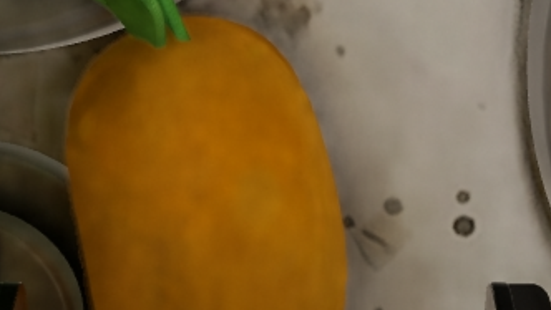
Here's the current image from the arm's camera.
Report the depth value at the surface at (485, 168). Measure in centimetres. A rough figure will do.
19
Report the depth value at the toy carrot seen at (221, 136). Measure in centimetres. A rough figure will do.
16
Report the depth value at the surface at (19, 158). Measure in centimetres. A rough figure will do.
20
